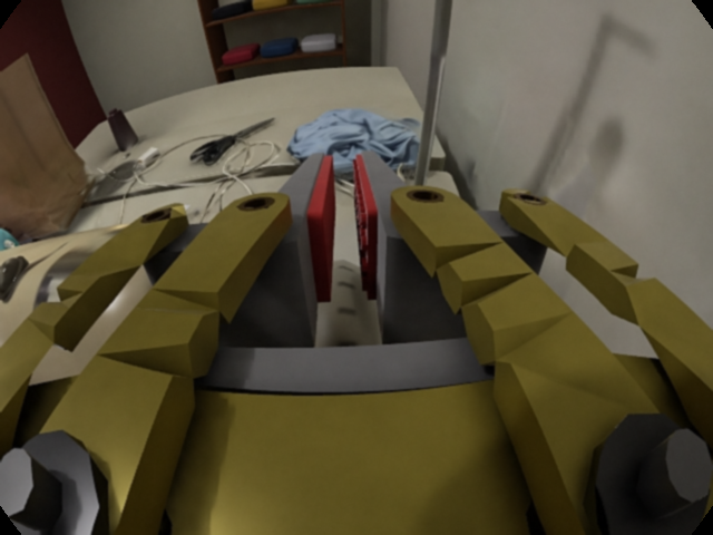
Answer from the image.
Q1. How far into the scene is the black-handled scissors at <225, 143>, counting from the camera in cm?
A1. Measured from the camera, the black-handled scissors at <225, 143> is 52.5 centimeters away.

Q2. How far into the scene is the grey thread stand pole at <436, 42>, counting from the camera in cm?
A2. Measured from the camera, the grey thread stand pole at <436, 42> is 23.3 centimeters away.

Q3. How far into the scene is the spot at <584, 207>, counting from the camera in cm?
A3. Measured from the camera, the spot at <584, 207> is 30.3 centimeters away.

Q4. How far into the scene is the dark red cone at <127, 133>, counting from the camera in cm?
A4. Measured from the camera, the dark red cone at <127, 133> is 56.5 centimeters away.

